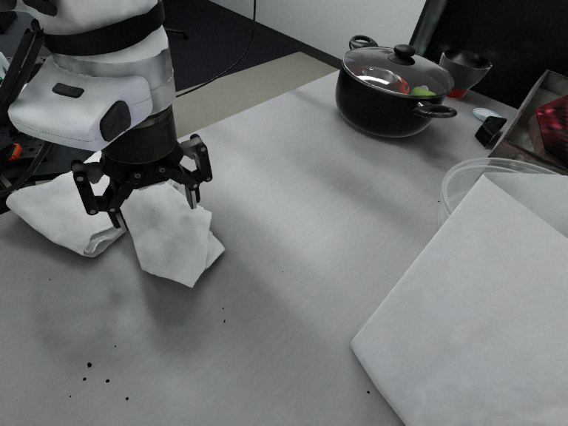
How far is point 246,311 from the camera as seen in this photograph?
0.389 metres

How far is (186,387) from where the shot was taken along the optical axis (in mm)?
326

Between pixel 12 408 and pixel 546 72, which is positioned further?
pixel 546 72

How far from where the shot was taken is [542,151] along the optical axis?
59.1cm

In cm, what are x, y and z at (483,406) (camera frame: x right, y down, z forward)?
(14.7, 14.2, 22.3)

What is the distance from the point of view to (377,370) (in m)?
0.332

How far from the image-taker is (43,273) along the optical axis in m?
0.395

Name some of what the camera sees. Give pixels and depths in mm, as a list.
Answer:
- glass lid (418, 83): 611 mm
- small black container (490, 129): 698 mm
- dark grey bowl (461, 67): 783 mm
- black pot (378, 106): 625 mm

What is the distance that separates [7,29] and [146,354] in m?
1.198

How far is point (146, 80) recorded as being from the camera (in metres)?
0.239

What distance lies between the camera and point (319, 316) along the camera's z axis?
15.55 inches

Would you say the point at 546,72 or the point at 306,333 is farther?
the point at 546,72

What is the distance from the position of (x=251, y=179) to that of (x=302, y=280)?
0.718ft

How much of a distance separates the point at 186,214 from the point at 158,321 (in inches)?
5.55

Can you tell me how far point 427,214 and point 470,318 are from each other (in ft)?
1.208

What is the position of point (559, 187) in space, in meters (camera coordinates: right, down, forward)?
(0.165, -0.015, 0.182)

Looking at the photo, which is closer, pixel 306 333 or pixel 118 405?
pixel 118 405

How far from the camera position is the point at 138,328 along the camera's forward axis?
36.2 centimetres
